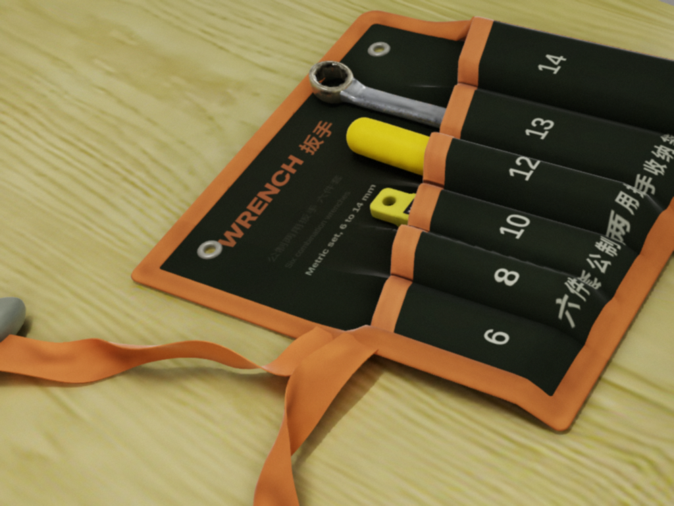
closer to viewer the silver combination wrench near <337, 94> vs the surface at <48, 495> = surface at <48, 495>
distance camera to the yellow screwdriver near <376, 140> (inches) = 26.0
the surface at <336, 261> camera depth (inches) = 24.9
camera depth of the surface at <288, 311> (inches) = 24.3
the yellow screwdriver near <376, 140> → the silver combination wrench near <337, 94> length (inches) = 2.1
